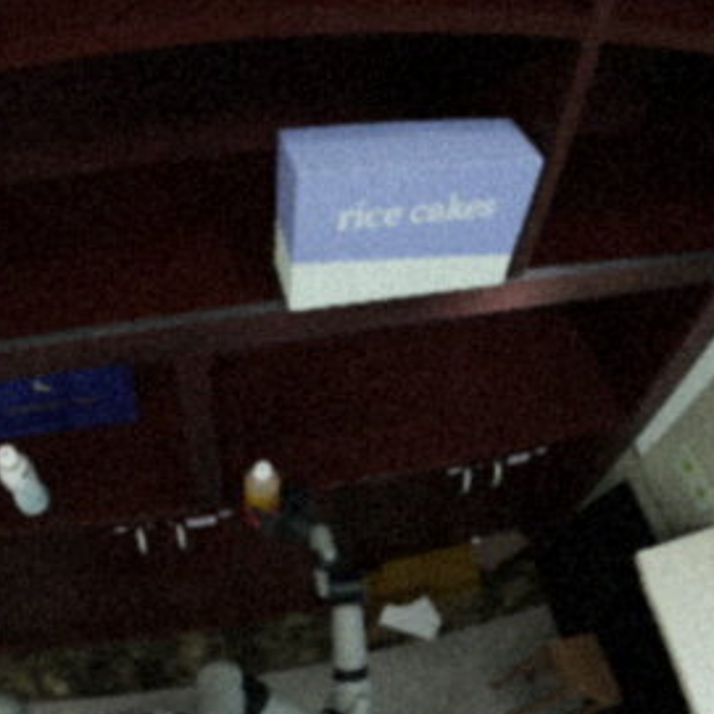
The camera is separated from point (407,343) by 5.5 ft.
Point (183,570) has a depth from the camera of 5.1 ft.
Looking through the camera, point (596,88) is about 4.1 ft away.
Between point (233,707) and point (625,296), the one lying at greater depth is point (625,296).
